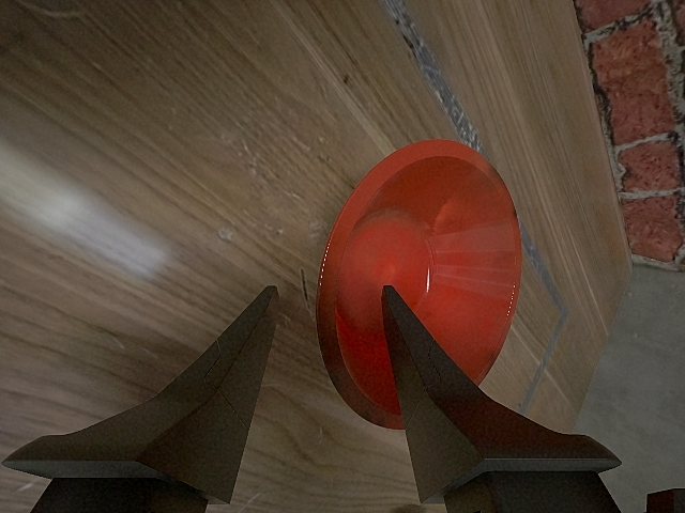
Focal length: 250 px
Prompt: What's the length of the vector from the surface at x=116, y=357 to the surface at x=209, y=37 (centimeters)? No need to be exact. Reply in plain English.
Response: It comes to 16 centimeters.

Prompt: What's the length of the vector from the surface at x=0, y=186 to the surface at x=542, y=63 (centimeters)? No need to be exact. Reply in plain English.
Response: It comes to 44 centimeters.

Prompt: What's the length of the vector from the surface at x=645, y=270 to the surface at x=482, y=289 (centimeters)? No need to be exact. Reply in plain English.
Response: It comes to 64 centimeters.

